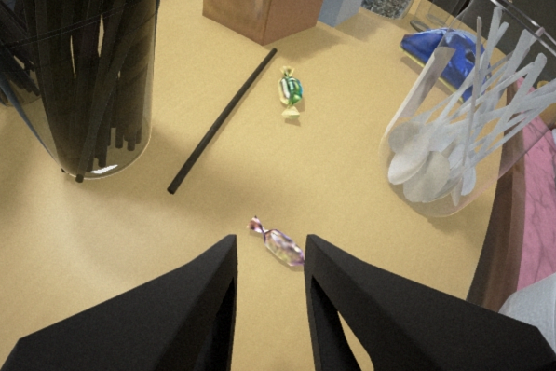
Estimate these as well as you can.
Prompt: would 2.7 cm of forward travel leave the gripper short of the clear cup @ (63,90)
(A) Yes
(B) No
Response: (A)

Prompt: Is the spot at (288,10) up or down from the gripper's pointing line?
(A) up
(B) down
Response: (A)

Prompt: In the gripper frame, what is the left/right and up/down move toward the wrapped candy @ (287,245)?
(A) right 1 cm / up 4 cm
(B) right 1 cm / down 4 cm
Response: (B)

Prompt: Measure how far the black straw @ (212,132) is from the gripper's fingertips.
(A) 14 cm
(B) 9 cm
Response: (A)

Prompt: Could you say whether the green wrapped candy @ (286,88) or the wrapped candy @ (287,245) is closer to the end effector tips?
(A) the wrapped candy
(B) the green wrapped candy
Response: (A)

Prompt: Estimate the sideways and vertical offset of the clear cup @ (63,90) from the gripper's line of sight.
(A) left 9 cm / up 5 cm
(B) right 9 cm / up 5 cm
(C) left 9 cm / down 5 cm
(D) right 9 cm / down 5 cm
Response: (A)

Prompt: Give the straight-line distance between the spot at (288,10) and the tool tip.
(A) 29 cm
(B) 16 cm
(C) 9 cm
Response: (A)

